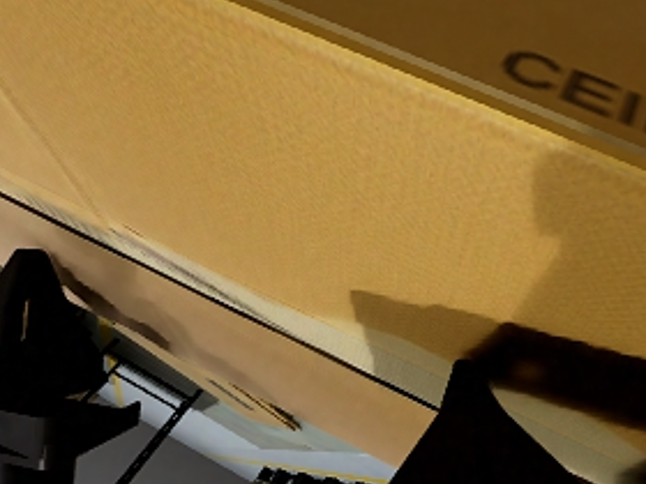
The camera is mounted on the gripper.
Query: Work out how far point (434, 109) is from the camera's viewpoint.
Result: 7.1 centimeters.
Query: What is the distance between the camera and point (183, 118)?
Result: 11.6 centimeters.
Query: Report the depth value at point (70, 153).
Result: 16.8 centimeters.
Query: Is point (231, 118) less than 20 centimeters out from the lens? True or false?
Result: True.
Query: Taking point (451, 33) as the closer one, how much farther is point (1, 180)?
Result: 15.9 centimeters.
